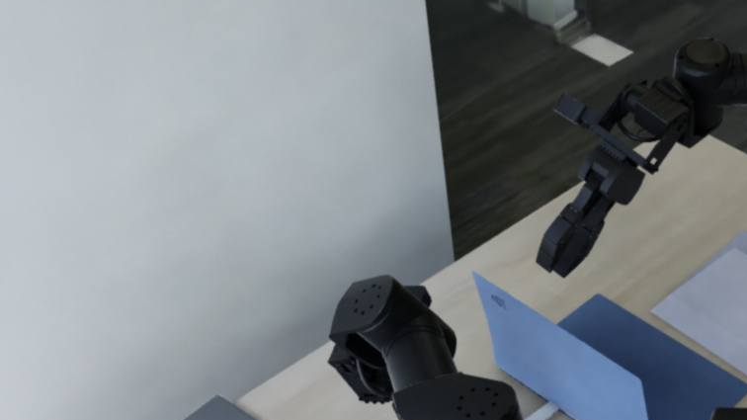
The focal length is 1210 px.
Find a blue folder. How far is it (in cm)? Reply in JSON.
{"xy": [657, 407], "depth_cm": 177.6}
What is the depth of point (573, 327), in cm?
191.6
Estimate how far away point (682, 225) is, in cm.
210.2
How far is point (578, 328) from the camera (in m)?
1.914
